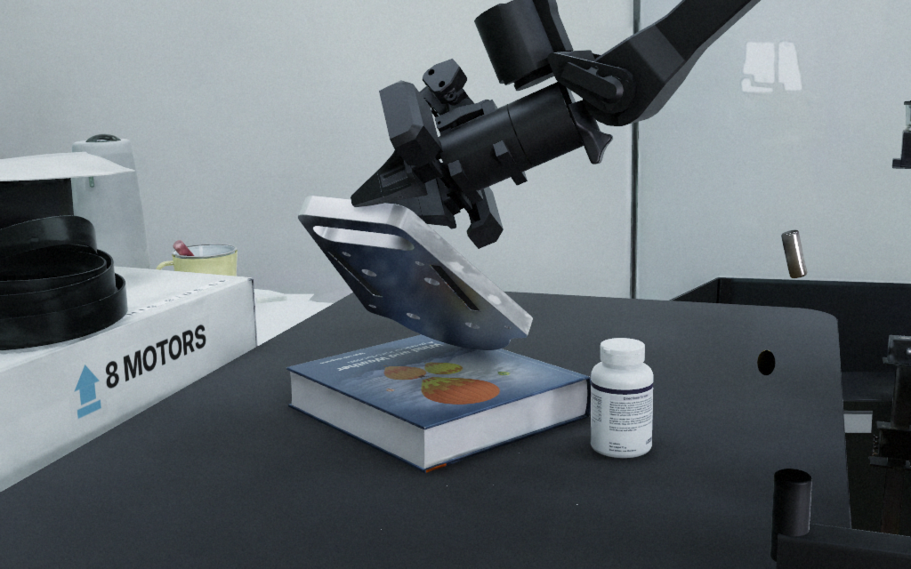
The white bottle near column 616, row 430 width? Answer: ~2.2 inches
real length of the white bottle near column 616, row 430? Answer: ~3.3 inches
Roughly how far is the white bottle near column 616, row 430 from the blue book near column 432, row 398 in the actual scene? Answer: ~6.8 inches
